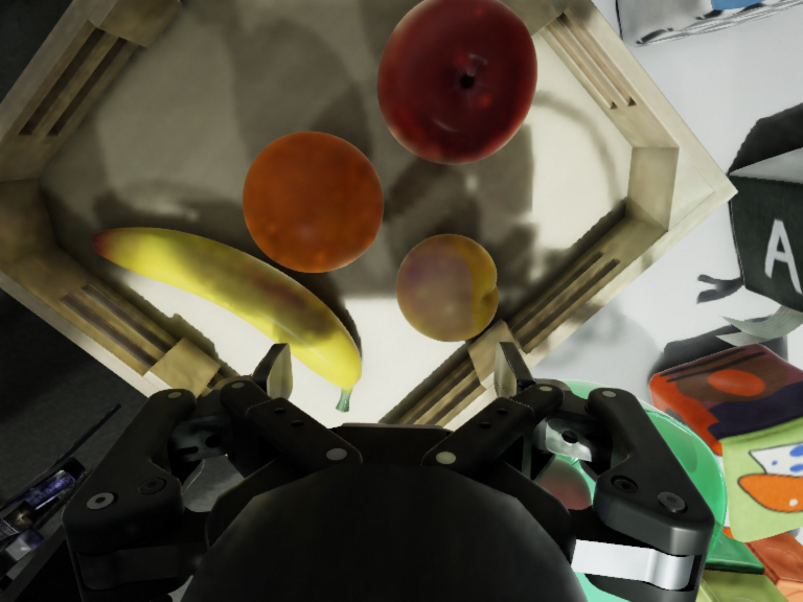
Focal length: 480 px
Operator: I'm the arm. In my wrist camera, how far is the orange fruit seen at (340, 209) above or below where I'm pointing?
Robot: 0.060m up
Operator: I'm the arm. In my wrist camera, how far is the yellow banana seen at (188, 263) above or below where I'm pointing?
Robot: 0.027m up
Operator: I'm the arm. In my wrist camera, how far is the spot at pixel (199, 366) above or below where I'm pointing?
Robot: 0.043m down
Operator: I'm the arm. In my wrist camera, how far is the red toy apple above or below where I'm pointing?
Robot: 0.116m up
